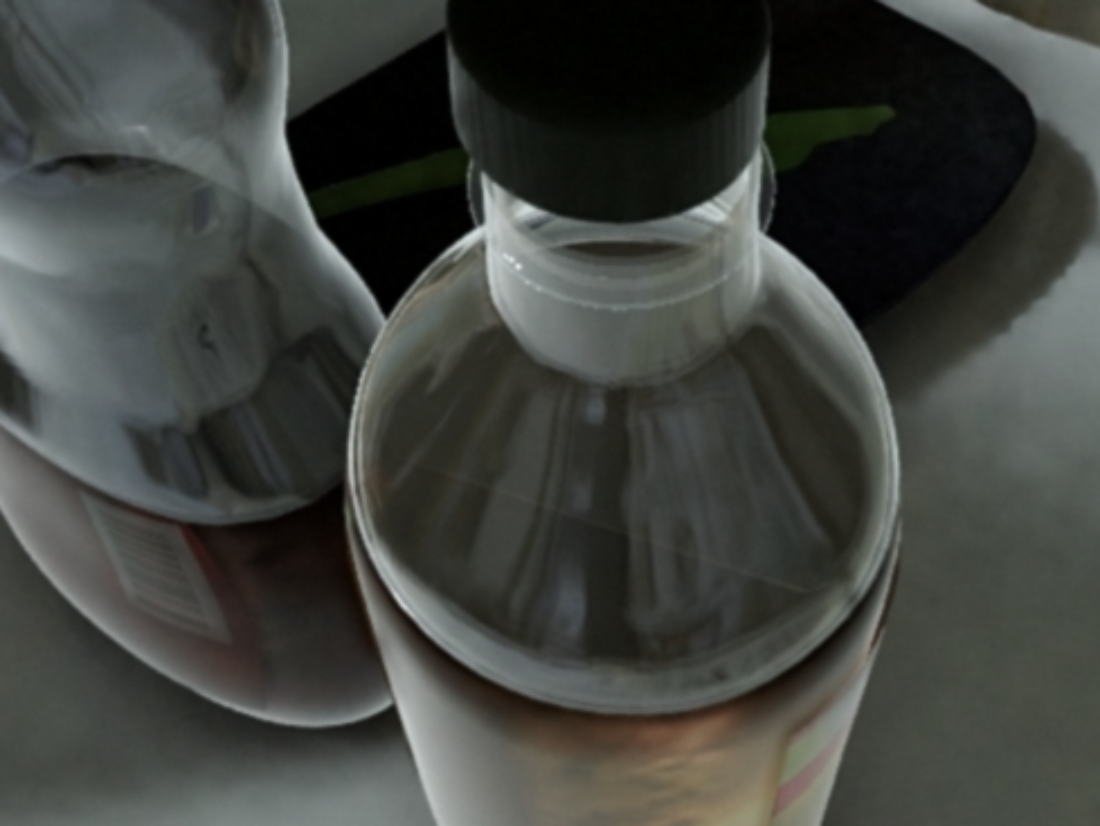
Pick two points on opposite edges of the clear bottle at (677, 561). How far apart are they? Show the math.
Real size: about 6.4 cm
Edge pixels: (355, 584), (901, 546)
Size in the image = sqrt((901 - 355)^2 + (584 - 546)^2) = 547 px
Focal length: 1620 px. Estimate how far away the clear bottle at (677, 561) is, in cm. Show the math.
Depth = focal length * real size / size in the image = 1620 * 6.4 / 547 = 19.0 cm
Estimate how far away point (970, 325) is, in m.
0.347
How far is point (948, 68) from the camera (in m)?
0.363
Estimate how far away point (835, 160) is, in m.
0.350
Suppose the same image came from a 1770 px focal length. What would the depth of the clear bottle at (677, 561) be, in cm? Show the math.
Depth = focal length * real size / size in the image = 1770 * 6.4 / 547 = 20.7 cm
